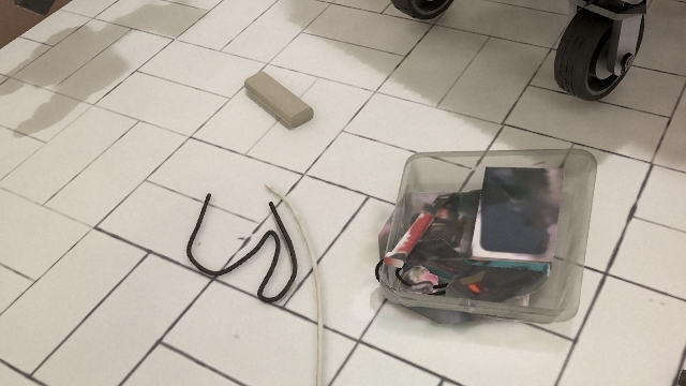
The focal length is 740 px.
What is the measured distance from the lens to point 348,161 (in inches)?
39.65

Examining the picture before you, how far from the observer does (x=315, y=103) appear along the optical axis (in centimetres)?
110.9

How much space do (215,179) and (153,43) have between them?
39.7 centimetres

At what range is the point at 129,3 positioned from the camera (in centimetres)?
139.9

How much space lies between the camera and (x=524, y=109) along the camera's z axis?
1.04 metres

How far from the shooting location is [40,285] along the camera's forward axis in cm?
90.6

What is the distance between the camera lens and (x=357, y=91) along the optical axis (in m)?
1.12

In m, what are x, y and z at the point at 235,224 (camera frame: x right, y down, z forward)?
(-0.137, 0.040, 0.944)

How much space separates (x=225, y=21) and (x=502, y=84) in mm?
513

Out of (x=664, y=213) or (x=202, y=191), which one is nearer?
(x=664, y=213)

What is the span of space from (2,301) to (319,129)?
0.47 metres

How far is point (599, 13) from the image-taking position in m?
0.92

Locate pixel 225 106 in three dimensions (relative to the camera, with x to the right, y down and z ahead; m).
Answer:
(-0.179, -0.131, 1.129)

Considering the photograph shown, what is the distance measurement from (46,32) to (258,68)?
446mm

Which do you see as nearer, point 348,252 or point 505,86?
point 348,252

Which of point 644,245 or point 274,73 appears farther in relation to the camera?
point 274,73

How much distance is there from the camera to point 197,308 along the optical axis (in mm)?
854
